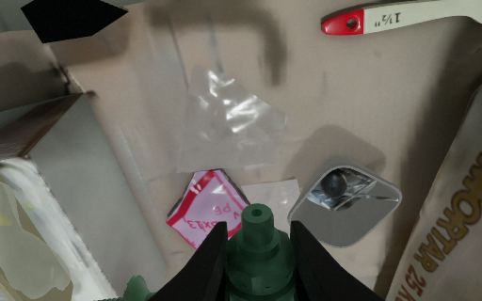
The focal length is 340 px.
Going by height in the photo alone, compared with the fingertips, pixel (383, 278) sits lower.
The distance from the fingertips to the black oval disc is 9.3 in.
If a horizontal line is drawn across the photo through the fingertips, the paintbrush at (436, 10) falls above it.
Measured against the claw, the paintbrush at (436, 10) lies right.
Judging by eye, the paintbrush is 10.0 in from the camera.
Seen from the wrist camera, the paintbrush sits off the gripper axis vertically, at 1.9 in up.
